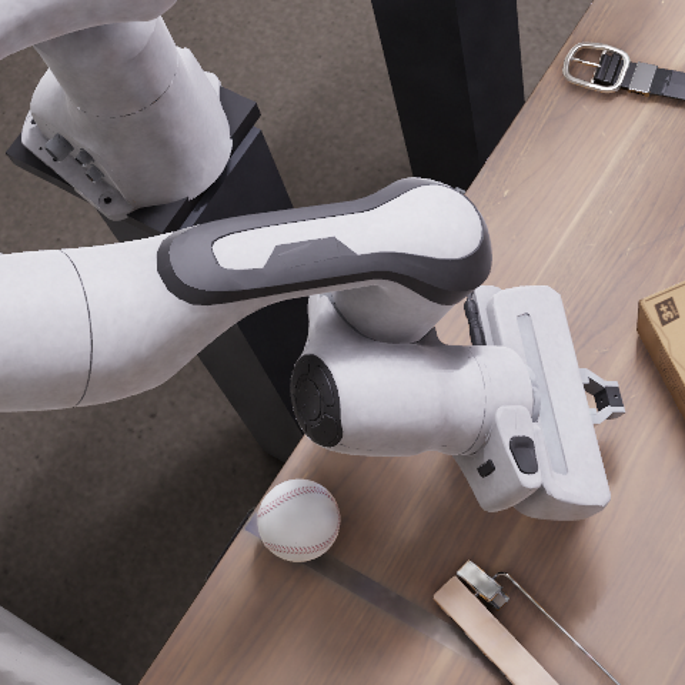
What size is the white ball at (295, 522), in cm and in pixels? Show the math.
Physical span ≈ 7.0 cm
Opposite edges: (269, 549), (327, 491)
Span in pixels = sqrt((327 - 269)^2 + (549 - 491)^2) = 82 px
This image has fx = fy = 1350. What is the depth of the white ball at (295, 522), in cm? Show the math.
Distance = focal length * physical span / span in pixels = 1350 * 7.0 / 82 = 115.2 cm
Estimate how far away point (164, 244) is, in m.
0.92
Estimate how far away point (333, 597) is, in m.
1.19
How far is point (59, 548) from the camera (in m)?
2.15
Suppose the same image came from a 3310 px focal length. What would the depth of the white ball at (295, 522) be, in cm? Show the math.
Distance = focal length * physical span / span in pixels = 3310 * 7.0 / 82 = 282.6 cm
